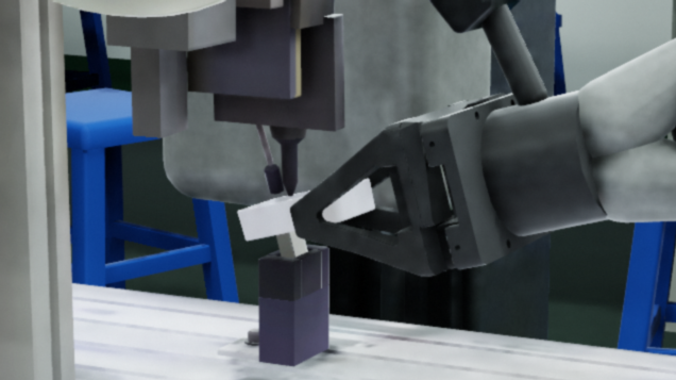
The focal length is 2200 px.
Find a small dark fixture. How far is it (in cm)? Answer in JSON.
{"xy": [294, 286], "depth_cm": 100.4}
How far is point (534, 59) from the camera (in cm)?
129.0
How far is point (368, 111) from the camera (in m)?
1.122
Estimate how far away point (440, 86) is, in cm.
112.4
